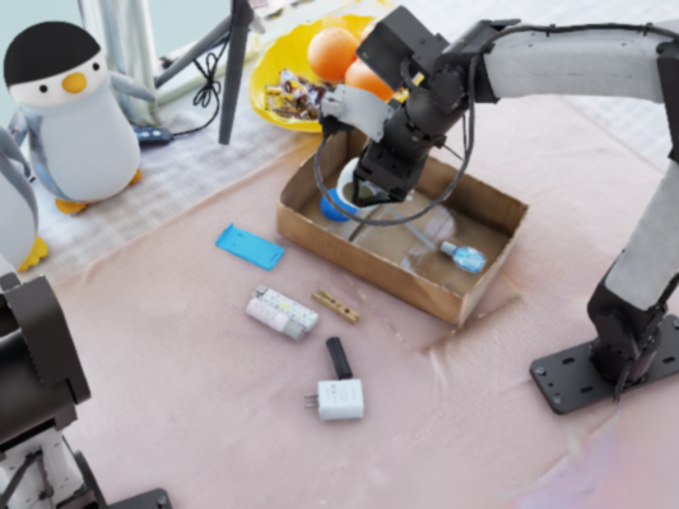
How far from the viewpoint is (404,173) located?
1057mm

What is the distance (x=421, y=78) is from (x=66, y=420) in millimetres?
857

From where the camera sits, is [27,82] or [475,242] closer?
[27,82]

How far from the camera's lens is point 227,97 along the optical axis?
1.280m

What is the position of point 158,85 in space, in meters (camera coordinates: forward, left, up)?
(1.356, 0.252, 0.235)

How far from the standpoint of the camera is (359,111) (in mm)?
1060

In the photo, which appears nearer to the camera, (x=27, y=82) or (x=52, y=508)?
(x=52, y=508)

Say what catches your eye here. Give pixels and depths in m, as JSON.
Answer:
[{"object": "white phone charger", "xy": [334, 393], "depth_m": 1.055}, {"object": "small penguin plush", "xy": [74, 136], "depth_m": 1.153}, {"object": "white patterned lighter", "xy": [307, 314], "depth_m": 1.134}, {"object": "black cylinder", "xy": [340, 368], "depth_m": 1.084}, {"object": "blue phone stand", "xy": [228, 241], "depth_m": 1.210}]

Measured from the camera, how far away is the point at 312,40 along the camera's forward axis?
1.358 metres

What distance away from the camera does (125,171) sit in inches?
47.94

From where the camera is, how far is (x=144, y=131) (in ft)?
4.293

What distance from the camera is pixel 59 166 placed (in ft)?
3.853

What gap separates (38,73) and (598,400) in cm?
72.6

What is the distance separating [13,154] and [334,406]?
467 mm

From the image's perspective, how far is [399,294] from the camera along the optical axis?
3.793ft

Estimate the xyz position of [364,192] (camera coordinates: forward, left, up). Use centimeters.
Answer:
(114.8, -3.0, 7.3)

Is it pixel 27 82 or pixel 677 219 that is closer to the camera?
pixel 677 219

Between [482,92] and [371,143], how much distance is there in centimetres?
16.9
